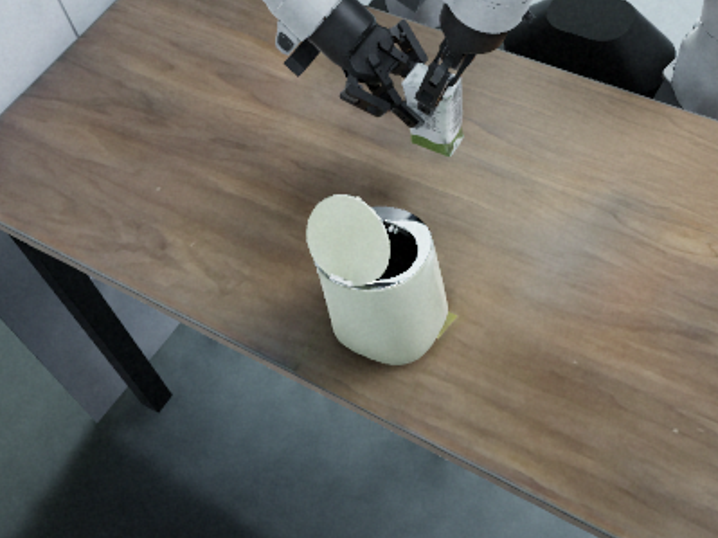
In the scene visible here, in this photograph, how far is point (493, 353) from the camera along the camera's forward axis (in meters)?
1.105

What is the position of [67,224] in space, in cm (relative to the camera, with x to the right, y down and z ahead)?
(-40.3, -6.2, 131.5)

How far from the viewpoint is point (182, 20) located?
151.9cm

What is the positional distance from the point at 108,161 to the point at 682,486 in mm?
894

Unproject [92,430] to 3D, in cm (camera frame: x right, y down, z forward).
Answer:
(-56.1, 34.2, 198.5)

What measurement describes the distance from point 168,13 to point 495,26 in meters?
0.753

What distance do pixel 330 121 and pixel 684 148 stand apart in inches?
19.25

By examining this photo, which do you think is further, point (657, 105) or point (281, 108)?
point (281, 108)

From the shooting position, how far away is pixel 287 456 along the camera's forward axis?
6.189 feet

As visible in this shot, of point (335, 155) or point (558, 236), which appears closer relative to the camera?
point (558, 236)

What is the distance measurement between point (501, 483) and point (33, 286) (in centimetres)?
99.6

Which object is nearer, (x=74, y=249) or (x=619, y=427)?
(x=619, y=427)

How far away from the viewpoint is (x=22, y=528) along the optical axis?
188.5 cm

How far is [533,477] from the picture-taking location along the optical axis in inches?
39.86

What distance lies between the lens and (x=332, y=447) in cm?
188.3

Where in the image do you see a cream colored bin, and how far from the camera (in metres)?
[387,335], 1.055 metres

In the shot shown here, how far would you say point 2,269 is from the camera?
62.69 inches

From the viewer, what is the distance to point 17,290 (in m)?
1.640
